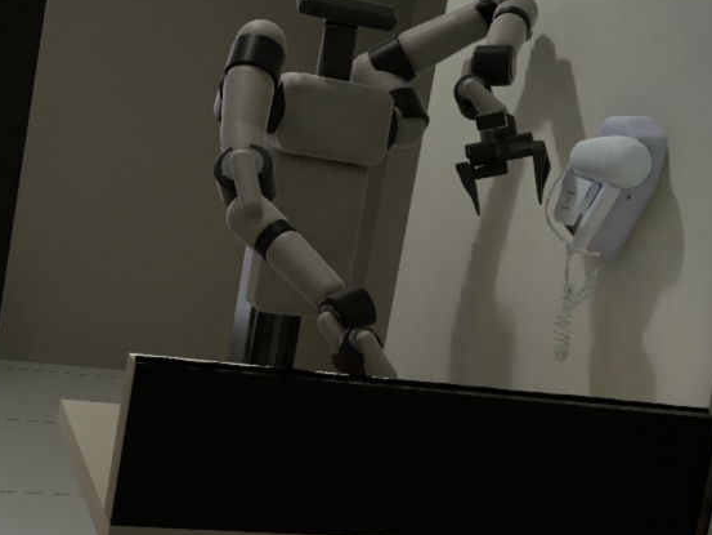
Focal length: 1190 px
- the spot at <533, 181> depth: 2.09 metres
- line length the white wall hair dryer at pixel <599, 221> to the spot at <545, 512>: 0.47 metres
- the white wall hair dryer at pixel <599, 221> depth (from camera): 1.76 metres
